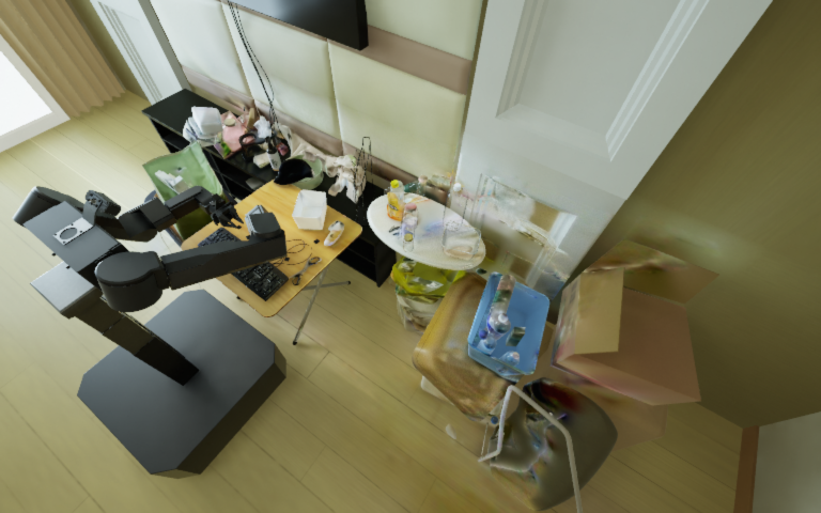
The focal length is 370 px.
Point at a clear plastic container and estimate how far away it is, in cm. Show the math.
Location: (459, 237)
Endpoints: (442, 236), (478, 245)
Apparent span = sqrt((478 - 442)^2 + (245 - 236)^2) = 37 px
Physical span: about 14.6 cm
Depth = focal length * physical span / apparent span = 370 * 14.6 / 37 = 146.0 cm
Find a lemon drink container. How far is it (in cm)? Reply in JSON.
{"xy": [396, 200], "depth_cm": 147.0}
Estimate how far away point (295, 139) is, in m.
2.030
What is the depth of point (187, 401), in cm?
147.1
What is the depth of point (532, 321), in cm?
155.5
